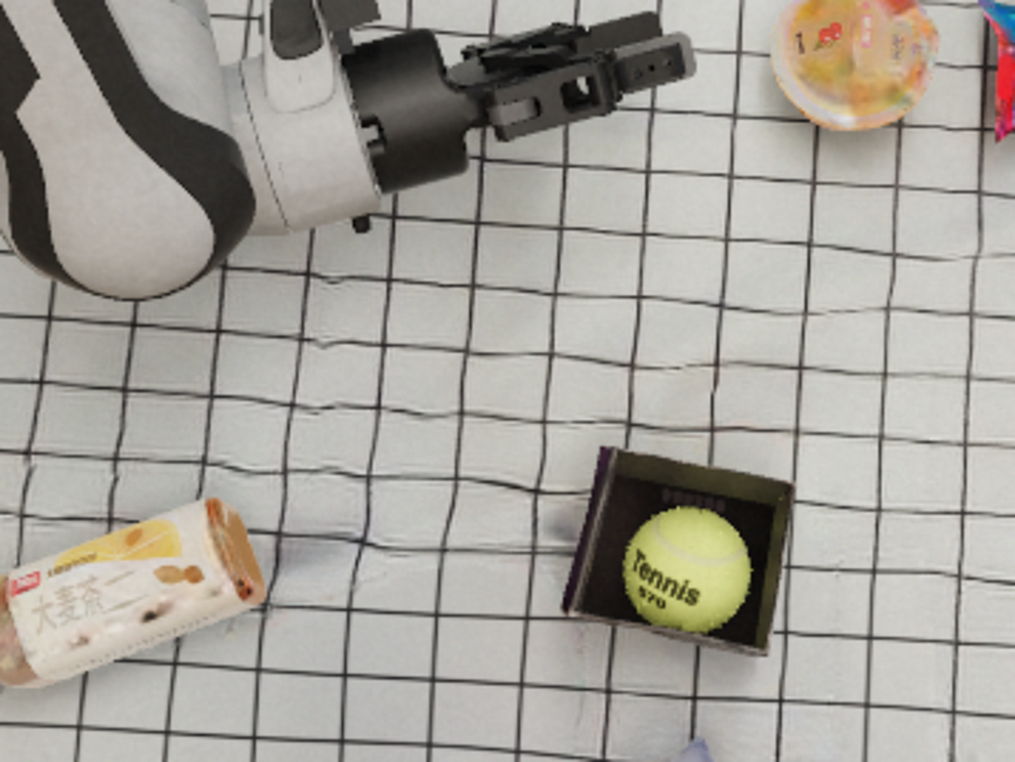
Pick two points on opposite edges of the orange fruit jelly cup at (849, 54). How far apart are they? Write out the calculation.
True span ≈ 9.1 cm
Opposite edges: (770, 54), (934, 54)
Span in the image = 934 - 770 = 164 px
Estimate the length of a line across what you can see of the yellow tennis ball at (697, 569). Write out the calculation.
True span ≈ 6.7 cm
Opposite edges: (625, 555), (750, 580)
Span in the image = √((750 - 625)² + (580 - 555)²) = 127 px
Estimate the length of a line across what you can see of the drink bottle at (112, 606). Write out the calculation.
True span ≈ 6.6 cm
Opposite edges: (88, 541), (130, 653)
Span in the image = √((130 - 88)² + (653 - 541)²) = 120 px
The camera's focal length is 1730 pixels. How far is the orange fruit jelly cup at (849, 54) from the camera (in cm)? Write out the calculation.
Depth = focal length · true span / span in the image = 1730 · 9.1 / 164 = 96.0 cm
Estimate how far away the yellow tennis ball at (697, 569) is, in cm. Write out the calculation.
Depth = focal length · true span / span in the image = 1730 · 6.7 / 127 = 91.3 cm
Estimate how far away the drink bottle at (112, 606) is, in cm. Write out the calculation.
Depth = focal length · true span / span in the image = 1730 · 6.6 / 120 = 95.2 cm
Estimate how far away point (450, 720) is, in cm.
95.2
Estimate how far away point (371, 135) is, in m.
0.838
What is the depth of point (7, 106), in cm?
65.7
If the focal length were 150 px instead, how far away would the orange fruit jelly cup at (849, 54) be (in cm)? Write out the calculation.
Depth = focal length · true span / span in the image = 150 · 9.1 / 164 = 8.3 cm
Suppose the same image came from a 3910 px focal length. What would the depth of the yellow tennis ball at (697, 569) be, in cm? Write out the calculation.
Depth = focal length · true span / span in the image = 3910 · 6.7 / 127 = 206.3 cm
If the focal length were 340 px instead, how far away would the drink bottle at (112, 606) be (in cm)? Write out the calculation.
Depth = focal length · true span / span in the image = 340 · 6.6 / 120 = 18.7 cm
